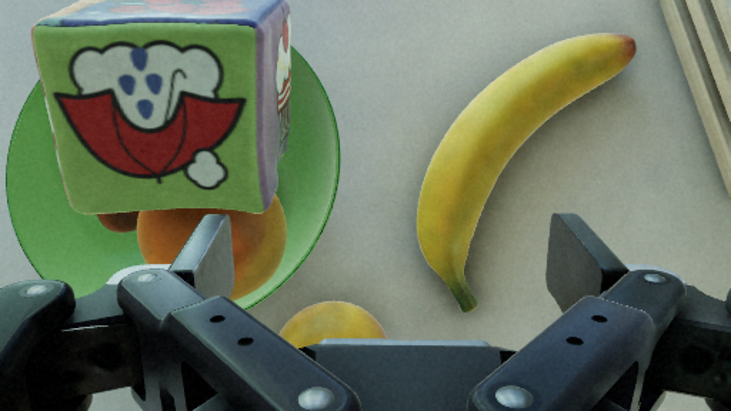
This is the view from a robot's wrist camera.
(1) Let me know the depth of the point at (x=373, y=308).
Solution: 349 mm.
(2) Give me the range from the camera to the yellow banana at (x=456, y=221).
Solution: 320 mm.
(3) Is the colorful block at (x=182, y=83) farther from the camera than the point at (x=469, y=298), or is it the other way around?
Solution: The point at (x=469, y=298).
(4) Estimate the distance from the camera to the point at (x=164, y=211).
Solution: 276 mm.
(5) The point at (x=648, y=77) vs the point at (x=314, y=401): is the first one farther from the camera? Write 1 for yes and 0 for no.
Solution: 1
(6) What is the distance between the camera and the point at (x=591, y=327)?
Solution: 97 mm.
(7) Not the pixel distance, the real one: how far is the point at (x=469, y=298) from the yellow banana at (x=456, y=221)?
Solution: 42 mm.
